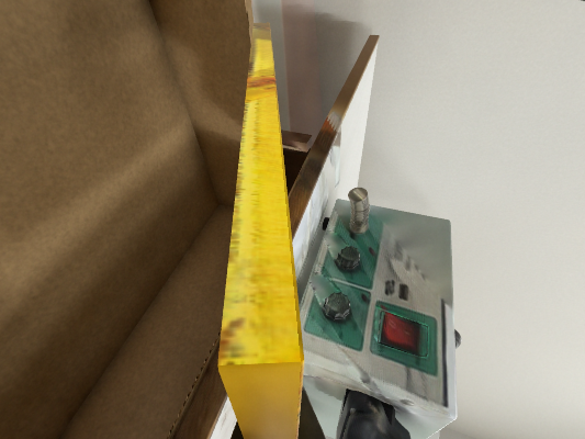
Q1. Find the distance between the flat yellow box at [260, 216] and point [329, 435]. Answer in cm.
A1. 42.6 cm

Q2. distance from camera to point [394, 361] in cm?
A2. 22.7 cm

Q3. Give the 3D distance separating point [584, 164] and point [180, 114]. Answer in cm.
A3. 80.2 cm

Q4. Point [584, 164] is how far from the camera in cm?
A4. 63.1 cm

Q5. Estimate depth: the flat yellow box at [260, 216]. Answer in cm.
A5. 4.9 cm

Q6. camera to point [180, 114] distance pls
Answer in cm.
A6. 26.4 cm

